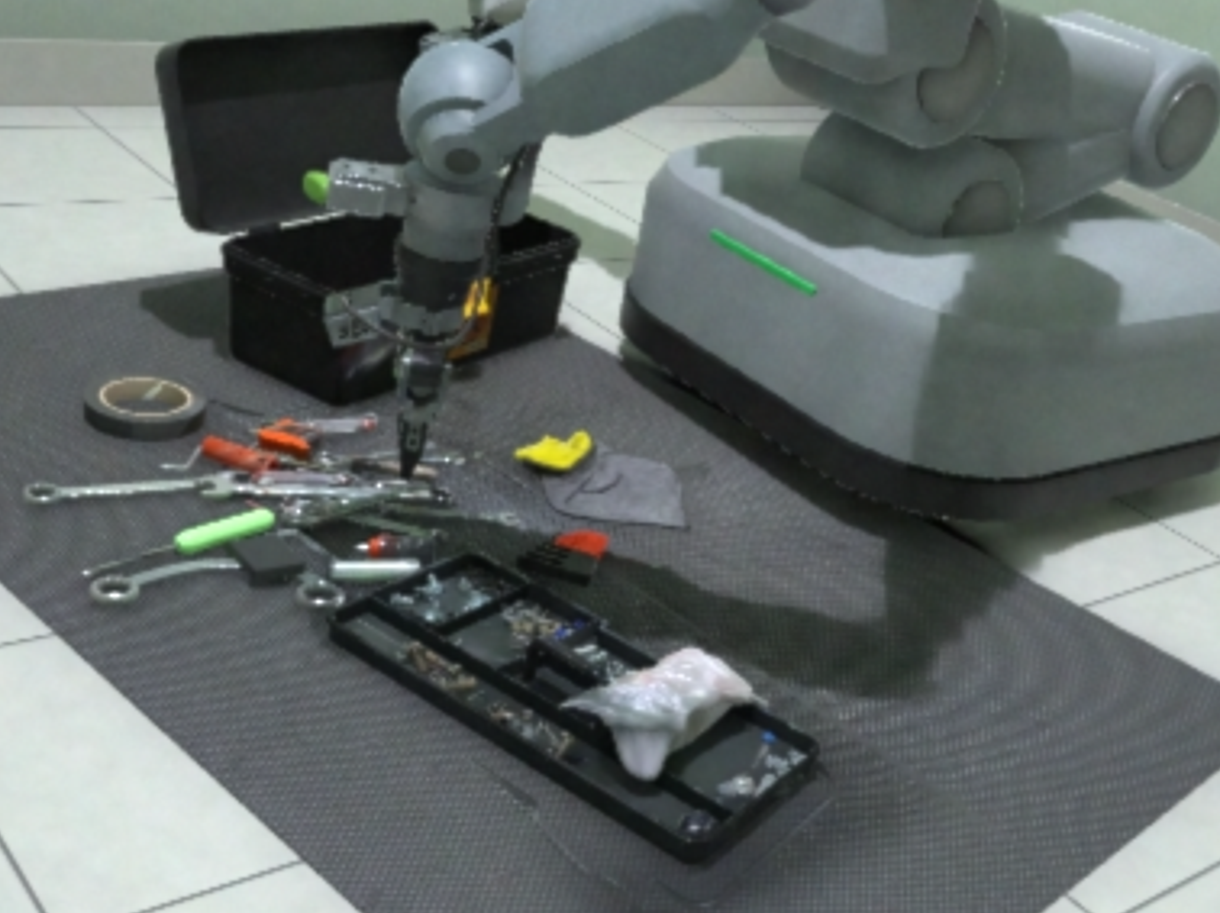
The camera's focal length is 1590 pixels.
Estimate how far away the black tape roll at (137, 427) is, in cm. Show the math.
Real span ≈ 10.5 cm
Opposite edges: (83, 406), (205, 406)
Apparent span = 205 − 83 = 122 px
Distance = focal length × real span / apparent span = 1590 × 10.5 / 122 = 136.8 cm
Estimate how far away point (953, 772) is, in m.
1.22
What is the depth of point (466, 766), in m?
1.11
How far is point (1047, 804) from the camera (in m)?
1.20
